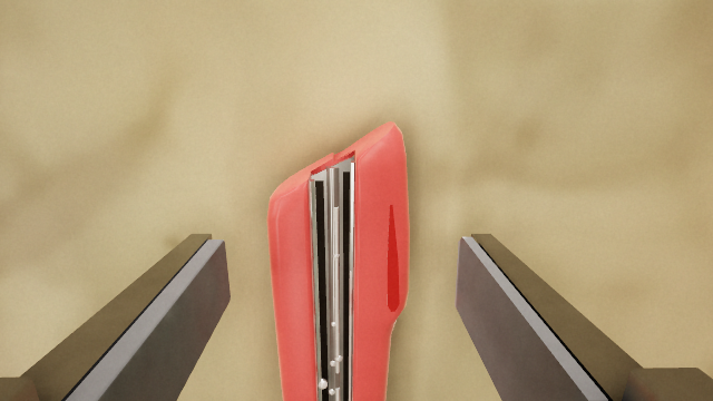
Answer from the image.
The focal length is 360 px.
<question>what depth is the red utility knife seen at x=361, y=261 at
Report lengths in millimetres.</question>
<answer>79 millimetres</answer>
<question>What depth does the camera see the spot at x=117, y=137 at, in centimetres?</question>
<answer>8.0 centimetres</answer>
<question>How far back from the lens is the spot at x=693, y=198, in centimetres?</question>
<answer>9.0 centimetres</answer>
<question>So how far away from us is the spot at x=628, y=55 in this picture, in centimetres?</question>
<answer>7.7 centimetres</answer>
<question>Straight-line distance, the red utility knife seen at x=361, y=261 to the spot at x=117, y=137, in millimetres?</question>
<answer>60 millimetres</answer>
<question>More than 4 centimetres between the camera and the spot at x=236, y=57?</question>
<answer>yes</answer>
